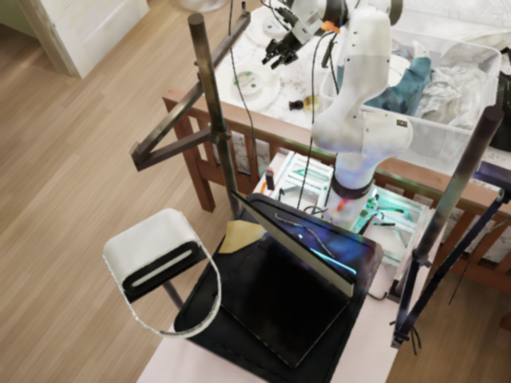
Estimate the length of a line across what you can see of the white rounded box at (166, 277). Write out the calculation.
Physical size ≈ 25.7 cm
Endpoints: (137, 224), (198, 333)
Size in pixels = √((198 − 137)² + (333 − 224)²) = 125 px
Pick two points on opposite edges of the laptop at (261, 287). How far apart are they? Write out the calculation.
Physical size ≈ 26.0 cm
Endpoints: (239, 321), (297, 234)
Size in pixels = √((297 − 239)² + (321 − 234)²) = 105 px
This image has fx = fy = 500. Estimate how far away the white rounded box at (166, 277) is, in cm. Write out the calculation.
Depth = focal length × physical size / size in pixels = 500 × 25.7 / 125 = 102.8 cm
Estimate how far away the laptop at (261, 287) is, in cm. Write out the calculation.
Depth = focal length × physical size / size in pixels = 500 × 26.0 / 105 = 123.8 cm
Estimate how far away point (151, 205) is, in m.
2.649
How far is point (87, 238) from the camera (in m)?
2.579
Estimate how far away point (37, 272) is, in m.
2.502
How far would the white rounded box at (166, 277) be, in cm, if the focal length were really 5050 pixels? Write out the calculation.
Depth = focal length × physical size / size in pixels = 5050 × 25.7 / 125 = 1038.3 cm
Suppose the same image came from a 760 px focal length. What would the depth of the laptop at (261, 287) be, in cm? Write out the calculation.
Depth = focal length × physical size / size in pixels = 760 × 26.0 / 105 = 188.2 cm
